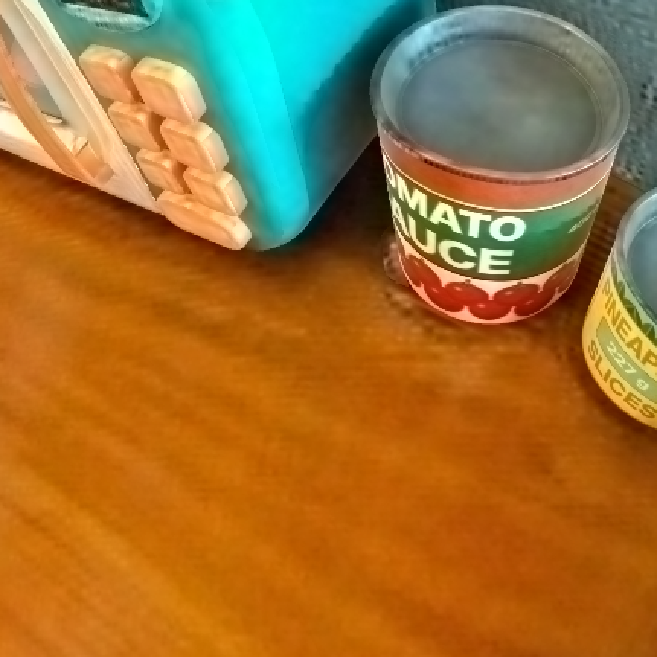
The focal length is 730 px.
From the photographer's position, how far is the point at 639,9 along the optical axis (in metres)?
0.200

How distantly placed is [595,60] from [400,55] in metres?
0.054

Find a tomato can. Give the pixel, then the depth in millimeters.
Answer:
(477,133), 191 millimeters

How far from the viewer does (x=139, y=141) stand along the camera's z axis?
8.29 inches

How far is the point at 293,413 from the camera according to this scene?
0.240 m

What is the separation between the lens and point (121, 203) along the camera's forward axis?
290 mm

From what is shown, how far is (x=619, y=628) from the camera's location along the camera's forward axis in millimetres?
195

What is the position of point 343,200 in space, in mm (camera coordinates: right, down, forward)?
(5, -48, 274)

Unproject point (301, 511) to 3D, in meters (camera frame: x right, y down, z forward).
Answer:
(-0.009, 0.057, 0.226)

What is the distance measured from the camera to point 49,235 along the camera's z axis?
0.951ft

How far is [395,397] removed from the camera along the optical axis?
0.237 meters

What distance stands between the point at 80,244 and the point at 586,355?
0.196 meters

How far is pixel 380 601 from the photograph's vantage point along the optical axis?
8.27 inches
